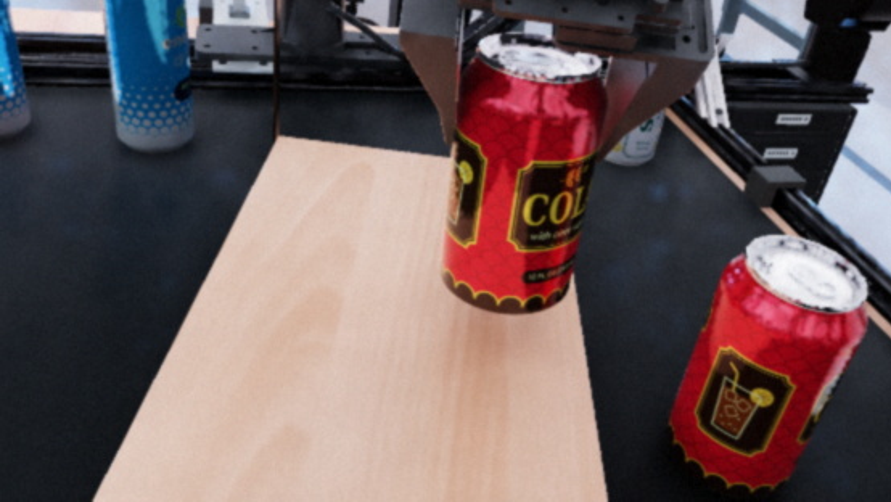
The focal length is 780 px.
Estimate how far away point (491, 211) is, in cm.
33.6
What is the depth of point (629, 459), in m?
0.398
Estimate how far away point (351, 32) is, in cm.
76.5
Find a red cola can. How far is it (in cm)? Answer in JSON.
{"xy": [554, 92], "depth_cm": 31.3}
